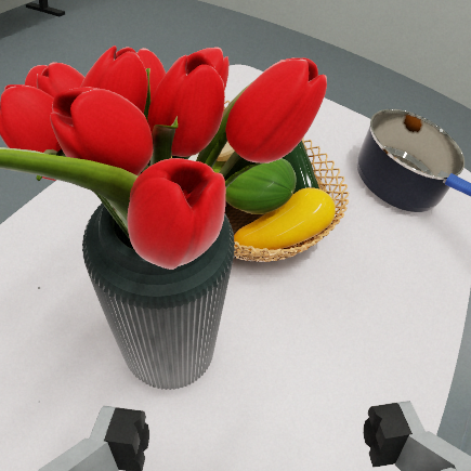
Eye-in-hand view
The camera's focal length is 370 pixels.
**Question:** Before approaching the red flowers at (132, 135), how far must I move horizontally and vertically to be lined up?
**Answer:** You'd go 44 mm left and 92 mm up.

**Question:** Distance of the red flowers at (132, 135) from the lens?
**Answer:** 126 mm.

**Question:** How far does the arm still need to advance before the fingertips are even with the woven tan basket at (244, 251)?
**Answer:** 279 mm forward.

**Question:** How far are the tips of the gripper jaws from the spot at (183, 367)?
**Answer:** My estimate: 184 mm.

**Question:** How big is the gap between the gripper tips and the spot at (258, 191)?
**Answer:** I estimate 309 mm.

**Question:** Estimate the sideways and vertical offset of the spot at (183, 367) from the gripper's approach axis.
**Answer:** Shift 52 mm left and 105 mm down.

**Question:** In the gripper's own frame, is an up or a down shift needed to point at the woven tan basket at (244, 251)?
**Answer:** It's down.

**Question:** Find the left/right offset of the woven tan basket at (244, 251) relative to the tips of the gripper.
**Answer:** About 2 mm left, I think.

